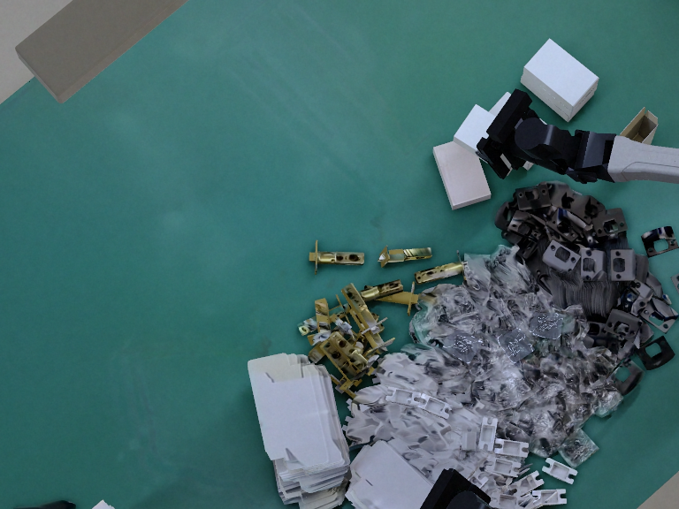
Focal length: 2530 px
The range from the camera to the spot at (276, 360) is 4.27 metres.
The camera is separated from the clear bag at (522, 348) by 4.34 metres.
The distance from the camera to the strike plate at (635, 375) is 4.37 metres.
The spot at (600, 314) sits 4.36 metres from the camera.
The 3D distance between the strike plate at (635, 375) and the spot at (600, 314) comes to 0.12 metres.
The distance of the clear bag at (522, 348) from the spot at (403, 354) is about 0.21 metres.
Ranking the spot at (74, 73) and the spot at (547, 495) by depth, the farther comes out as the spot at (547, 495).
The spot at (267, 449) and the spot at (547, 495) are 0.49 metres apart.
